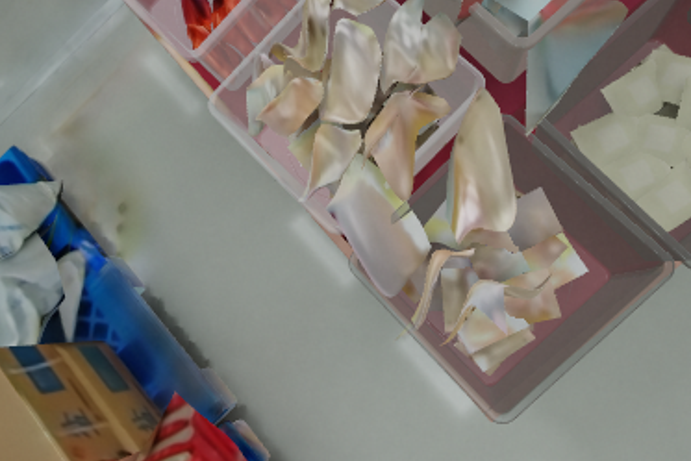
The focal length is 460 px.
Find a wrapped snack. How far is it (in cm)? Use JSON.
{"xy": [358, 208], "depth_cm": 62.6}
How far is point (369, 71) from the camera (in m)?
0.639
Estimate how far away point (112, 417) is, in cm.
122.7
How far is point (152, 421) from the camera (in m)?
1.347
